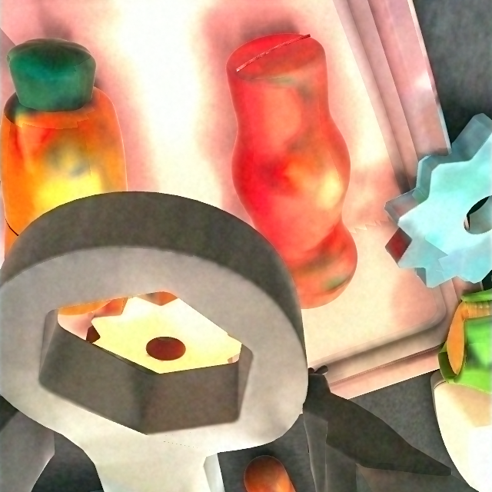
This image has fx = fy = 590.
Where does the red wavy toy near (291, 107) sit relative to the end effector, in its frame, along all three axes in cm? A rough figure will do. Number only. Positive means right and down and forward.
2, -3, 5
